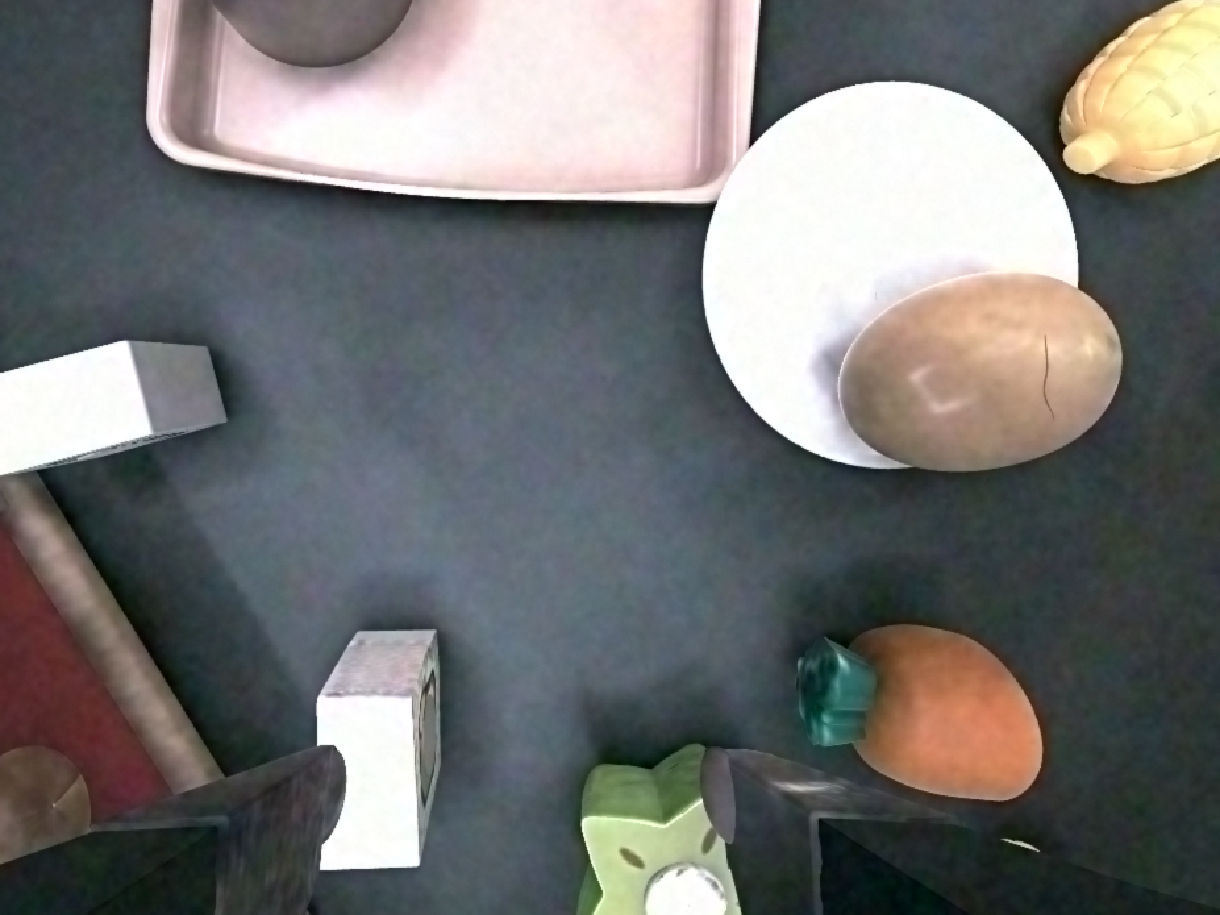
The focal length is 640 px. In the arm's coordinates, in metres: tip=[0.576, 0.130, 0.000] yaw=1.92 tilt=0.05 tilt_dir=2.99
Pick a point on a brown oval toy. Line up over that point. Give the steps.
Brown oval toy: pixel (1003, 375)
Where the gripper would land: (526, 577)
Error right in the image ≈ 0.096 m
Error up in the image ≈ 0.054 m
Image right, in the arm's axes = (cos(yaw), sin(yaw)) = (cos(1.92), sin(1.92)) = (-0.342, 0.940)
Image up, in the arm's axes = (-sin(yaw), cos(yaw)) = (-0.940, -0.342)
Move = error right × image right + error up × image up = 0.096 × (-0.342, 0.940) + 0.054 × (-0.940, -0.342) = (-0.084, 0.072) m
New position = tip + move = (0.576, 0.130) + (-0.084, 0.072) = (0.492, 0.202) m
Distance to move = √((-0.084)² + 0.072²) = 0.111 m
Lined up before moving (within 0.02 m)? 0.111 ≥ 0.02, so no
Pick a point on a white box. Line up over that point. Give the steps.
White box: pixel (55, 420)
Where the gripper would land: (526, 577)
Error right in the image ≈ -0.098 m
Error up in the image ≈ 0.045 m
Image right, in the arm's axes = (cos(yaw), sin(yaw)) = (cos(1.92), sin(1.92)) = (-0.342, 0.940)
Image up, in the arm's axes = (-sin(yaw), cos(yaw)) = (-0.940, -0.342)
Move = error right × image right + error up × image up = -0.098 × (-0.342, 0.940) + 0.045 × (-0.940, -0.342) = (-0.009, -0.108) m
New position = tip + move = (0.576, 0.130) + (-0.009, -0.108) = (0.567, 0.022) m
Distance to move = √((-0.009)² + (-0.108)²) = 0.108 m
Lined up before moving (within 0.02 m)? 0.108 ≥ 0.02, so no
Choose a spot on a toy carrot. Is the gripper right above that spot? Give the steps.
Toy carrot: pixel (882, 697)
Where the gripper would land: (526, 577)
Error right in the image ≈ 0.079 m
Error up in the image ≈ -0.017 m
Image right, in the arm's axes = (cos(yaw), sin(yaw)) = (cos(1.92), sin(1.92)) = (-0.342, 0.940)
Image up, in the arm's axes = (-sin(yaw), cos(yaw)) = (-0.940, -0.342)
Move = error right × image right + error up × image up = 0.079 × (-0.342, 0.940) + (-0.017) × (-0.940, -0.342) = (-0.011, 0.080) m
New position = tip + move = (0.576, 0.130) + (-0.011, 0.080) = (0.565, 0.210) m
Distance to move = √((-0.011)² + 0.080²) = 0.081 m
Lined up (within 0.02 m)? 0.081 ≥ 0.02, so no
